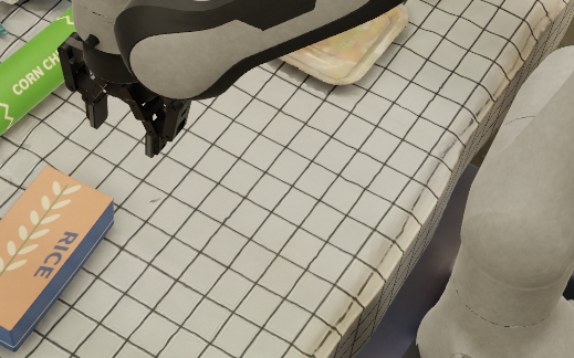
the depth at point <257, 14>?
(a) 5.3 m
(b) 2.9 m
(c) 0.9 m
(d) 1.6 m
(c) 0.9 m
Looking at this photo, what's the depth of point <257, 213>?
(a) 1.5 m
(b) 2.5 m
(a) 1.5 m
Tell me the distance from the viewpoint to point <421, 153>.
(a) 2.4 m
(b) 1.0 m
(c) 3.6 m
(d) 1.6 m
(d) 1.6 m
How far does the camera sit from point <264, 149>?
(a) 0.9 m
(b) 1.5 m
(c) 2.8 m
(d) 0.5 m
(b) 1.5 m
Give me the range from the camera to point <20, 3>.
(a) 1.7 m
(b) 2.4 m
(a) 1.7 m
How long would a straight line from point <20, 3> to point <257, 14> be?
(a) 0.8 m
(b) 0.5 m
(a) 0.8 m
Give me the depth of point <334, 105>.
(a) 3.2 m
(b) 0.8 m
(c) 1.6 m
(c) 1.6 m
